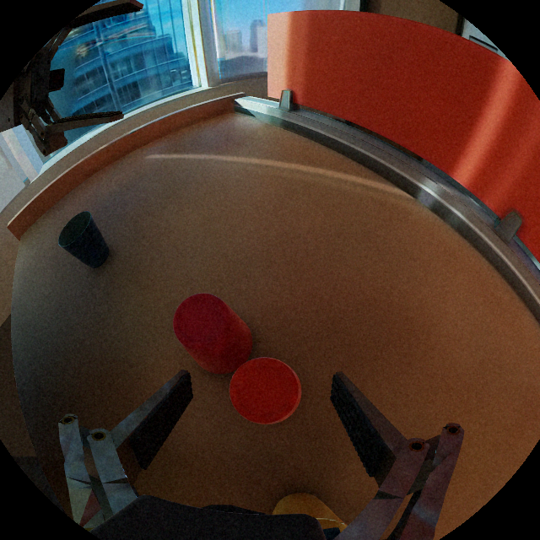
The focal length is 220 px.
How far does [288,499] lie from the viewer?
132 millimetres

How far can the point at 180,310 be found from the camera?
0.18m

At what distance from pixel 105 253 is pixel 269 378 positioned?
13.83 inches

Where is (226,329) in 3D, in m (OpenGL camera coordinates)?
(-0.036, -0.049, -0.175)

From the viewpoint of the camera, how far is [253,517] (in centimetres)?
1.3

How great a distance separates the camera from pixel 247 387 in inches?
5.84

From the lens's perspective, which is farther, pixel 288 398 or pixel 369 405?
pixel 288 398

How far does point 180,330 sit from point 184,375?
57 millimetres

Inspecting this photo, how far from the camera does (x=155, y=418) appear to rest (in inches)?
2.90

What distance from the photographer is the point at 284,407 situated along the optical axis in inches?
5.48

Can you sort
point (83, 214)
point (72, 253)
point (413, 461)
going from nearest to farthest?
1. point (413, 461)
2. point (72, 253)
3. point (83, 214)

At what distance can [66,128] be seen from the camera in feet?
0.33

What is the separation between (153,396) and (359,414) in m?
0.10

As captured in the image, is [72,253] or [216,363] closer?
[216,363]

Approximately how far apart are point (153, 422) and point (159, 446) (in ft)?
0.05

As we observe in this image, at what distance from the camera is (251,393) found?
146mm

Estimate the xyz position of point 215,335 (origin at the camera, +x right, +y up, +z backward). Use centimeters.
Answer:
(-4.4, -5.3, -17.0)
